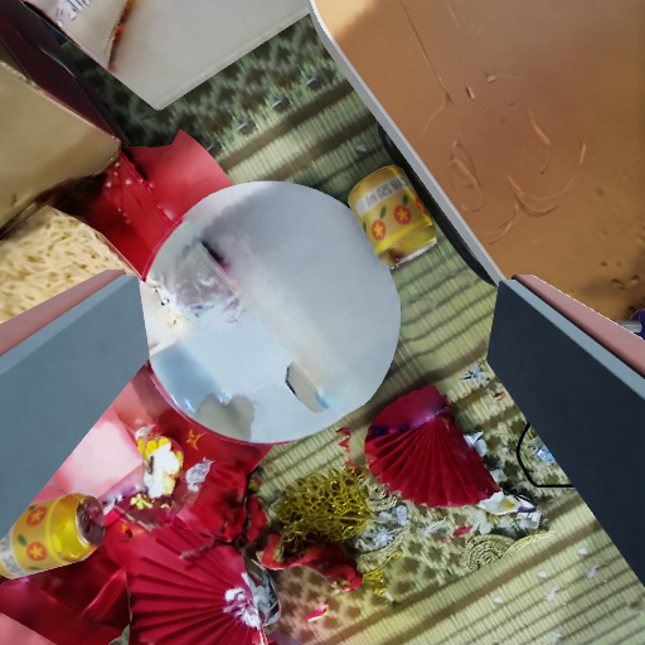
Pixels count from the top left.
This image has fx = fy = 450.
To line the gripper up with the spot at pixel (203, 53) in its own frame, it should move 11.9 cm left and 11.1 cm up.
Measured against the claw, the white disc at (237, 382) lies left.
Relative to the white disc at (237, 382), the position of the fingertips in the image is higher.
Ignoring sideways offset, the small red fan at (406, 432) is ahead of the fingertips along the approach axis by 31.8 cm.
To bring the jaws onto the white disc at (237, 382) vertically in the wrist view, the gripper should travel 20.0 cm down.
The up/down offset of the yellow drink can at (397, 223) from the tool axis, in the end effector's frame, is 4.3 cm down.
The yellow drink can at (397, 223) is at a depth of 44.5 cm.
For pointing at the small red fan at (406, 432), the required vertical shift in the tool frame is down.
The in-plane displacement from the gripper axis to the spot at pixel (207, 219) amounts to 12.0 cm left and 4.1 cm down.
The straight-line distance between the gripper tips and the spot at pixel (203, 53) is 43.0 cm.
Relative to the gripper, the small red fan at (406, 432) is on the right.
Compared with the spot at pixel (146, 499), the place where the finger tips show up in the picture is higher.
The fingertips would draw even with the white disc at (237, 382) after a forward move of 30.7 cm.
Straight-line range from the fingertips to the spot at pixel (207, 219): 37.7 cm.
